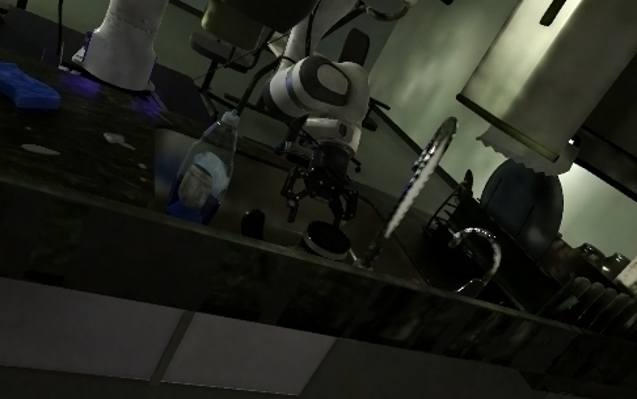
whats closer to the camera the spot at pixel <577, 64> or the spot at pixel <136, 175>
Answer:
The spot at pixel <577, 64>.
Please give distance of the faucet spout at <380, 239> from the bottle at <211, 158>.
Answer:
389 millimeters.
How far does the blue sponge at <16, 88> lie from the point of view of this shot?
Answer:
747 millimeters.
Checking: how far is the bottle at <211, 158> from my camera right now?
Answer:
893 millimeters.
